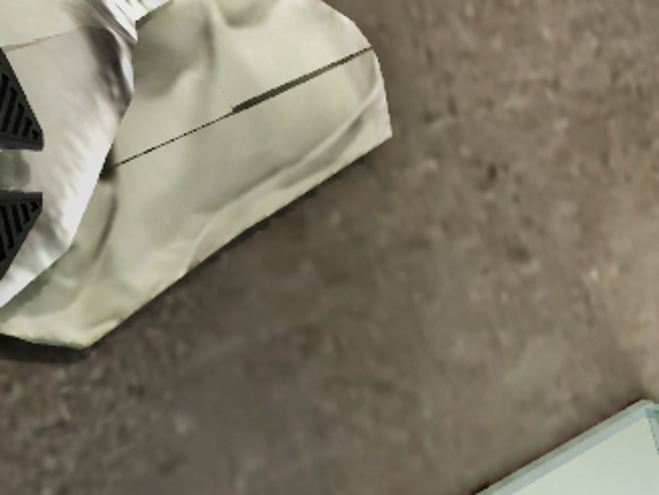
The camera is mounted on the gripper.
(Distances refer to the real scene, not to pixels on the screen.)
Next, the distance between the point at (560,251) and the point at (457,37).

approx. 4 in

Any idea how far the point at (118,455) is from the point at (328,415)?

approx. 3 in

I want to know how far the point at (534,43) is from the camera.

approx. 15 in

